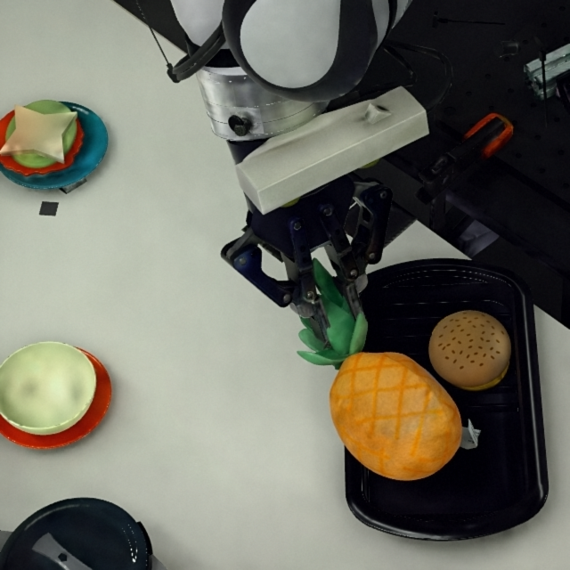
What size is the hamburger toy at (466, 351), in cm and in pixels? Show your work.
Real size ≈ 6.5 cm
Edges: (441, 377), (498, 320)
Size in the image = √((498 - 441)² + (377 - 320)²) = 81 px
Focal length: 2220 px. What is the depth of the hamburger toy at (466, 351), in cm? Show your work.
Depth = focal length · real size / size in the image = 2220 · 6.5 / 81 = 178.1 cm
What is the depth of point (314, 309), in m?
1.63
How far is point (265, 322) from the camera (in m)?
1.81
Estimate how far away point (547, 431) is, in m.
1.73
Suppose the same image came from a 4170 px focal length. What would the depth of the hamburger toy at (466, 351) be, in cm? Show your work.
Depth = focal length · real size / size in the image = 4170 · 6.5 / 81 = 334.6 cm
